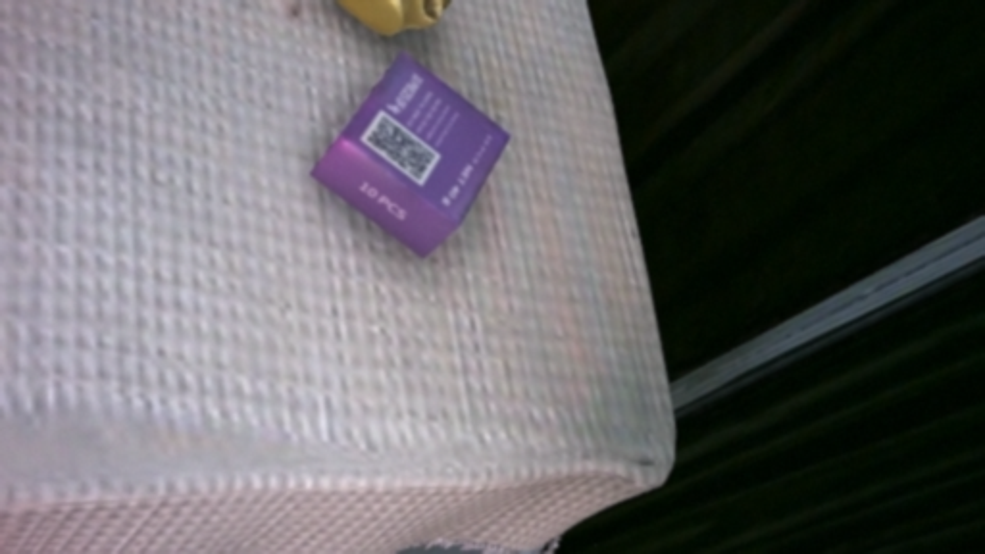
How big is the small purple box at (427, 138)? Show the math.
True size ~ 7.4 cm
Edge pixels: (369, 218), (460, 96)
Size in pixels = sqrt((460 - 369)**2 + (218 - 96)**2) = 152 px
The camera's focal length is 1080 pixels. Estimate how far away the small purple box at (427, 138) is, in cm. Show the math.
Distance = focal length * true size / size in pixels = 1080 * 7.4 / 152 = 52.6 cm
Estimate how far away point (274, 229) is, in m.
0.47
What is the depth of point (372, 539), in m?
0.51
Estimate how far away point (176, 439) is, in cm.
41.2
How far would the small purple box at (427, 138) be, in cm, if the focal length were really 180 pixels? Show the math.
Distance = focal length * true size / size in pixels = 180 * 7.4 / 152 = 8.8 cm
